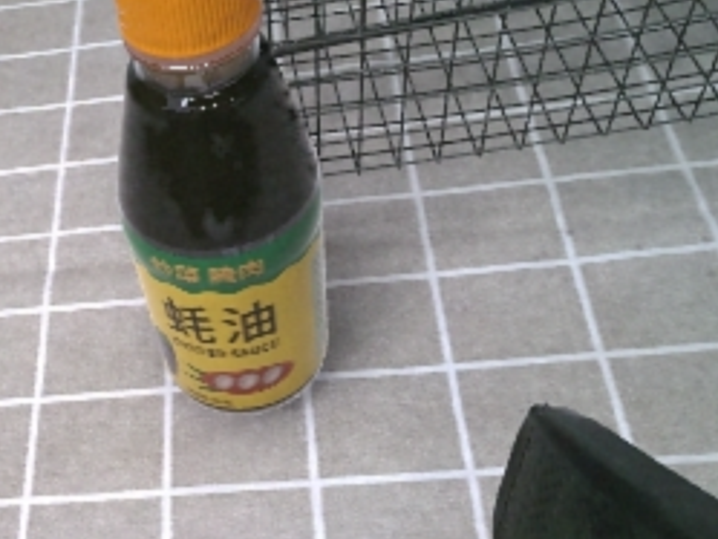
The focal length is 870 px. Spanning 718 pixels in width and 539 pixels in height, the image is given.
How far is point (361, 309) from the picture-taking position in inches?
12.35

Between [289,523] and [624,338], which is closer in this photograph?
[289,523]

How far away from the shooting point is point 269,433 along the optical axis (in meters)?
0.282

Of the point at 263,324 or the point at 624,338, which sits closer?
the point at 263,324

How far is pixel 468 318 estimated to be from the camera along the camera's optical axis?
312 millimetres

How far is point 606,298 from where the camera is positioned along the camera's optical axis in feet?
1.045

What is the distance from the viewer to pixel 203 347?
0.818ft

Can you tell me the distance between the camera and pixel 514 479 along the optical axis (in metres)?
0.121

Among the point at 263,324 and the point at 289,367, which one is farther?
the point at 289,367

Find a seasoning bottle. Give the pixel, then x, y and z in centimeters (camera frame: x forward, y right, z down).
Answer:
(232, 177), at (20.6, -3.0, -2.2)

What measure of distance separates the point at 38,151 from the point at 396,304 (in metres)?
0.172

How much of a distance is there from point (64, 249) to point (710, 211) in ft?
0.768

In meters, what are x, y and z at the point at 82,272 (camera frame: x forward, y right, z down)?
(0.323, -0.106, 0.000)

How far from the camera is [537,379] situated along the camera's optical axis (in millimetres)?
297

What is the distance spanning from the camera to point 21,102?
1.268 feet

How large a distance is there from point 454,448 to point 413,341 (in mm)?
42

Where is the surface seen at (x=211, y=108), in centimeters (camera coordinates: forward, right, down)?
(19.6, -3.3, -3.6)

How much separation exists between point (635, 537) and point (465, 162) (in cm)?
27.2
